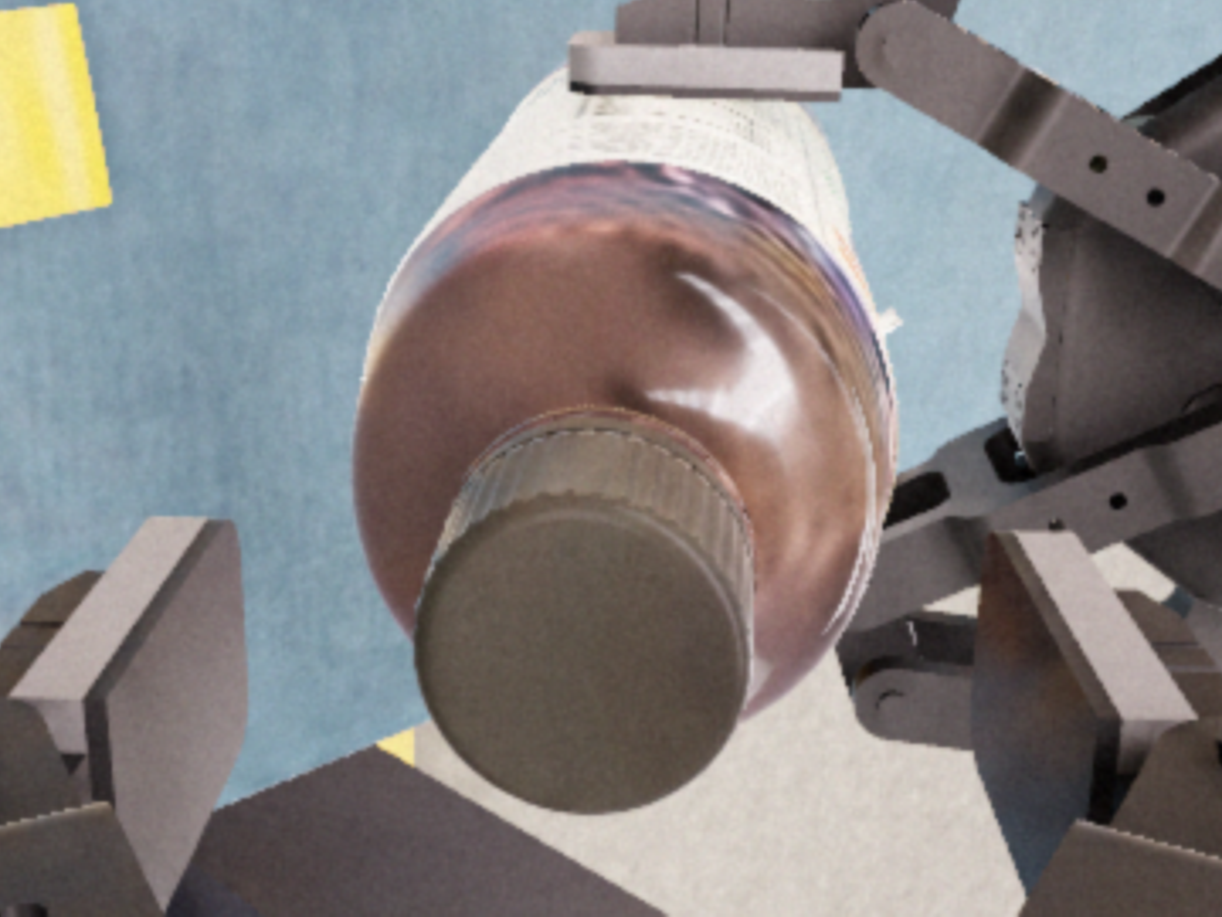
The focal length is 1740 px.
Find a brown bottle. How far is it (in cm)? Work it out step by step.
Pixel: (755, 259)
Opposite edges: (377, 315), (899, 446)
Size in pixels = sqrt((899 - 377)^2 + (446 - 315)^2) = 538 px
True size: about 5.7 cm
Depth = focal length * true size / size in pixels = 1740 * 5.7 / 538 = 18.4 cm
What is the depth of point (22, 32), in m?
0.369
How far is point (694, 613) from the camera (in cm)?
14.3
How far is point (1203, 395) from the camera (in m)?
0.244
